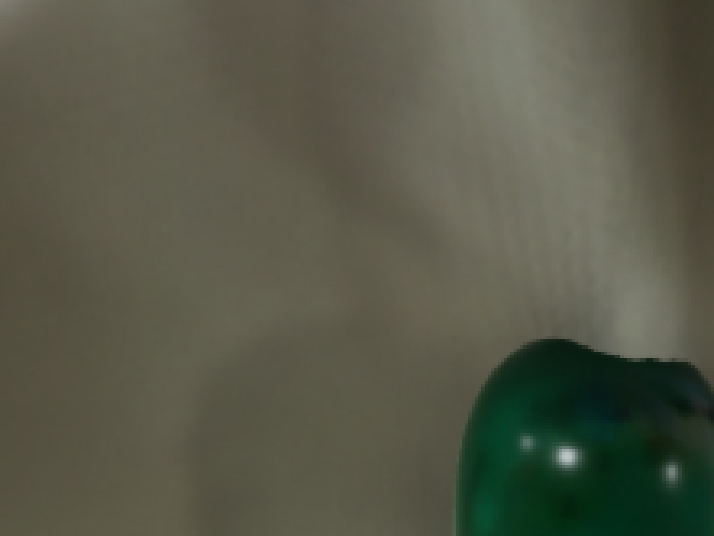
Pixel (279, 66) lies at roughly 11 cm from the camera.
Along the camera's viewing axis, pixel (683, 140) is 10 cm out.
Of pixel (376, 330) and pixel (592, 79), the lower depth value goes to pixel (592, 79).
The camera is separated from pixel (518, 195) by 11 cm.
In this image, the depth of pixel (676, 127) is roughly 10 cm.
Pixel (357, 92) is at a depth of 11 cm.
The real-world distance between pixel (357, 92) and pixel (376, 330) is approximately 2 cm.
